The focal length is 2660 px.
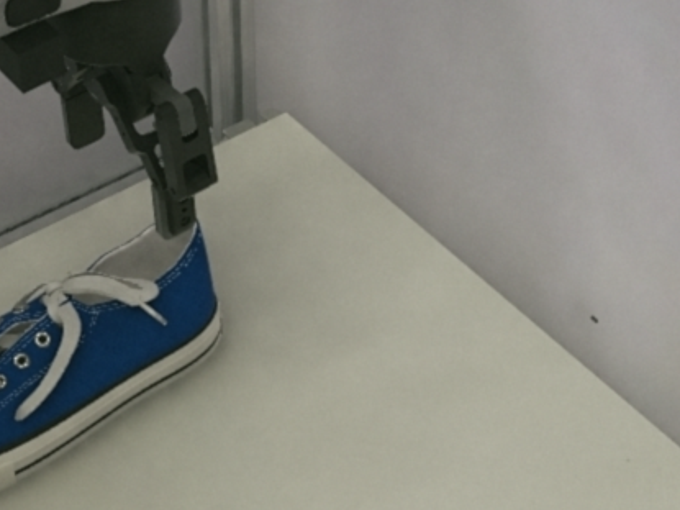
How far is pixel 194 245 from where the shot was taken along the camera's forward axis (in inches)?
60.21

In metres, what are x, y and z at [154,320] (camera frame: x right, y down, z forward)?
(-0.106, 0.037, 1.518)

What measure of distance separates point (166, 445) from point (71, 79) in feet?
0.750

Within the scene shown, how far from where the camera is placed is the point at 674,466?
150.1 cm

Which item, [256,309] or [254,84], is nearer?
[256,309]

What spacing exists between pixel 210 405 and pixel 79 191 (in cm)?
25.0

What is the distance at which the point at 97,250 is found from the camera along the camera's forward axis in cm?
163.4

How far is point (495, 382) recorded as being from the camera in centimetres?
155.0

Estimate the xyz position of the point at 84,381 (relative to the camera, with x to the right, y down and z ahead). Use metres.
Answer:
(-0.145, 0.071, 1.500)

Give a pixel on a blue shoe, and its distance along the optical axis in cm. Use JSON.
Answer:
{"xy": [94, 327], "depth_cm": 150.2}

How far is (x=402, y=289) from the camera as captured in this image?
5.277 ft

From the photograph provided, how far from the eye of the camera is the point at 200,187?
137.8 cm

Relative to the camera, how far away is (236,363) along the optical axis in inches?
61.46

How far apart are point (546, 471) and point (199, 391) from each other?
20.8 cm

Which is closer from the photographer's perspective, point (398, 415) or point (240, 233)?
point (398, 415)

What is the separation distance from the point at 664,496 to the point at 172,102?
0.367 metres

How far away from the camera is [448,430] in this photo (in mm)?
1521

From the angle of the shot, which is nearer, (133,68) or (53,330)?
(133,68)
